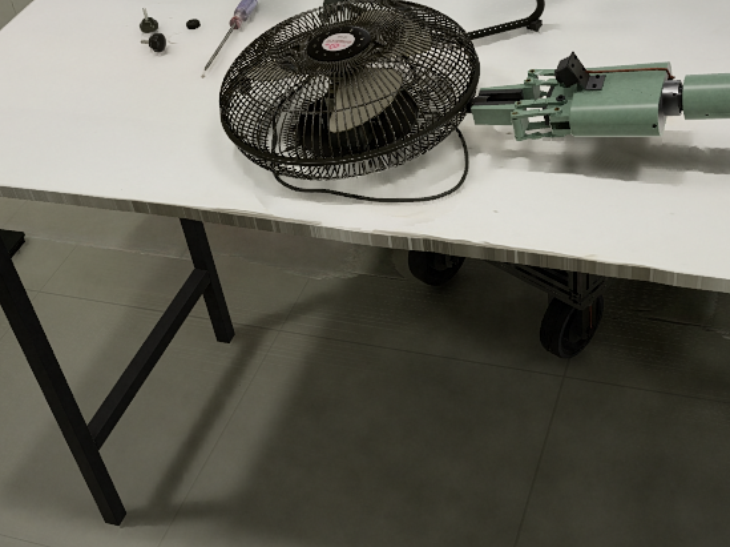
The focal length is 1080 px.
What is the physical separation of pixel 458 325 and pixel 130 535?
76.1 centimetres

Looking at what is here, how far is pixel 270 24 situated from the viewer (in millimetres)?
1539

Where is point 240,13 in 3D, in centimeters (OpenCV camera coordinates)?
(-17.8, -36.9, 153.9)

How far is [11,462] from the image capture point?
2073 millimetres

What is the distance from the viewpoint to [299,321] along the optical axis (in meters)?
2.268

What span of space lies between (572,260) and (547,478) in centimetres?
88.7

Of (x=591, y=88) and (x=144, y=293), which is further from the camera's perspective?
(x=144, y=293)

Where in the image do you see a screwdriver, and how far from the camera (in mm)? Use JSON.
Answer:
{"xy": [245, 13], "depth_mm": 1543}

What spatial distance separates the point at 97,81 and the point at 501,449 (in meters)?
0.964

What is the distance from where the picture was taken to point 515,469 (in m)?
1.905

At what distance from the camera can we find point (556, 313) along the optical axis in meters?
1.988

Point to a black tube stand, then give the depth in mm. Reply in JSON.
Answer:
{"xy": [536, 21], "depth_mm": 1420}

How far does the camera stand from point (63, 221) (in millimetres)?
2647

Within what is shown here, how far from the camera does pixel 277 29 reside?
50.63 inches

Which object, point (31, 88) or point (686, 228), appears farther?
point (31, 88)

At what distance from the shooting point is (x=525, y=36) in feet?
4.673

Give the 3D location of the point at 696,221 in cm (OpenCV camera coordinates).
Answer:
(34.0, -5.3, 110.0)

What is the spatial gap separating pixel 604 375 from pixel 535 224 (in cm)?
98.7

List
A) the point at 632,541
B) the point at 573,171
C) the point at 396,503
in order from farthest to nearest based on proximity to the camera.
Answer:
the point at 396,503
the point at 632,541
the point at 573,171
